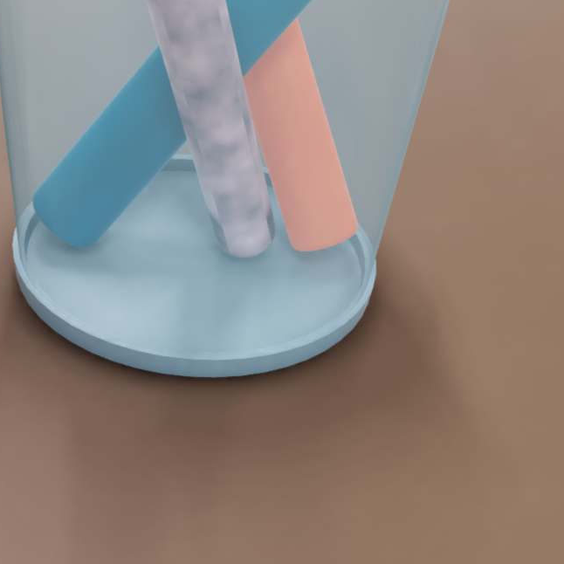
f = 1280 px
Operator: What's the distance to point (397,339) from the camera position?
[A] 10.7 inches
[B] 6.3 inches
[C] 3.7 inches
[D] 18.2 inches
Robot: [A] 10.7 inches
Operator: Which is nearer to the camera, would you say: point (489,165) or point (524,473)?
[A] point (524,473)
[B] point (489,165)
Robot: [A] point (524,473)
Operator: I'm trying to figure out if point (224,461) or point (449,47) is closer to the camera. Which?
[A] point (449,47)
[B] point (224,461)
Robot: [B] point (224,461)
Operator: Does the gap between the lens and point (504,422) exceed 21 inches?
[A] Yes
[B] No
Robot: [B] No
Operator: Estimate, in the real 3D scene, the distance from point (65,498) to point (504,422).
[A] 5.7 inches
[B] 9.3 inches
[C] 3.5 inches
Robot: [C] 3.5 inches
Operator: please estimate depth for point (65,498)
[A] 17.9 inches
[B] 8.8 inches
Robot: [B] 8.8 inches
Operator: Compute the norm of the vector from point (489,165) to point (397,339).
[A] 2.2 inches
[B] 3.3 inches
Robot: [B] 3.3 inches
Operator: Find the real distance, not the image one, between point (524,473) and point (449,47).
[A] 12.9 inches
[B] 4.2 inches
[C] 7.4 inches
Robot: [C] 7.4 inches
